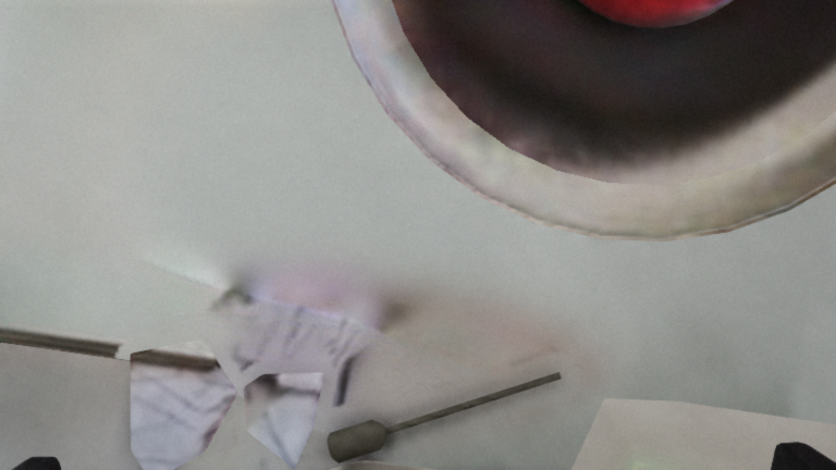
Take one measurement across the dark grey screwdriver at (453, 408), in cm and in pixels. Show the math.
True size ≈ 11.0 cm
Endpoints: (328, 449), (560, 375)
Apparent size = √((560 - 328)² + (449 - 375)²) = 244 px
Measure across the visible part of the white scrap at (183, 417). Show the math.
True size ≈ 5.7 cm
Endpoints: (183, 342), (183, 463)
Apparent size = 463 - 342 = 121 px
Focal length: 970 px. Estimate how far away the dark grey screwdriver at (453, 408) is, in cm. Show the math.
Distance from the camera = focal length × true size / apparent size = 970 × 11.0 / 244 = 43.7 cm
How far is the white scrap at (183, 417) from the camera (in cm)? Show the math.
Distance from the camera = focal length × true size / apparent size = 970 × 5.7 / 121 = 45.7 cm
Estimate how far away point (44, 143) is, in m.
0.440
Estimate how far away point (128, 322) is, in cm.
44.9
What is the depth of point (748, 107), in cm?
19.5
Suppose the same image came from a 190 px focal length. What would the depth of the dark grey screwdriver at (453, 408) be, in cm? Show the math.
Distance from the camera = focal length × true size / apparent size = 190 × 11.0 / 244 = 8.6 cm
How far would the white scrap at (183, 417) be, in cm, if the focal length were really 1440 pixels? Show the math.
Distance from the camera = focal length × true size / apparent size = 1440 × 5.7 / 121 = 67.8 cm
